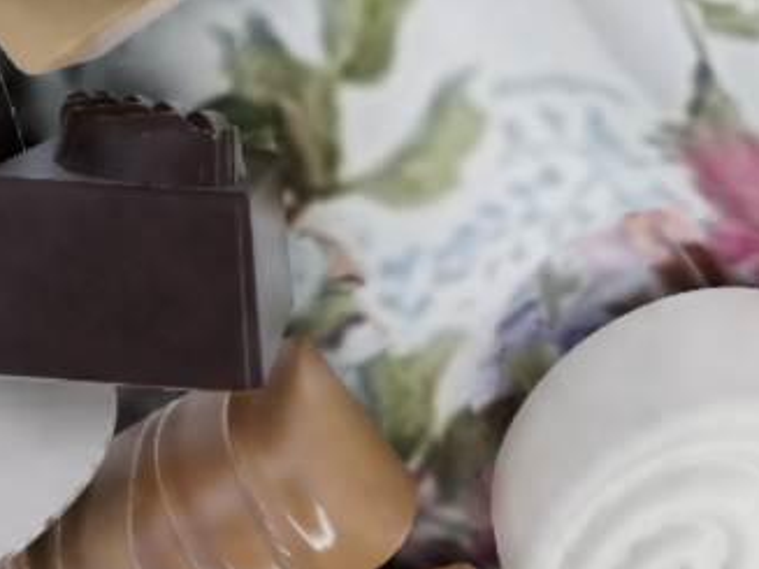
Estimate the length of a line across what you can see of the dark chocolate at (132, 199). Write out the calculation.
Real size ~ 2.1 cm
Edge pixels: (120, 385), (140, 95)
Size in pixels = sqrt((140 - 120)**2 + (385 - 95)**2) = 291 px
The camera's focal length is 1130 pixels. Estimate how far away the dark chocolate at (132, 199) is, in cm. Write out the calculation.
Distance = focal length * real size / size in pixels = 1130 * 2.1 / 291 = 8.2 cm
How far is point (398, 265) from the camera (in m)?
0.098
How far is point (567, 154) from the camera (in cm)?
9.4
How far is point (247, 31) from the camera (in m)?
0.090
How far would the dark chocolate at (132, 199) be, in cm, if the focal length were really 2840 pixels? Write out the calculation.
Distance = focal length * real size / size in pixels = 2840 * 2.1 / 291 = 20.5 cm
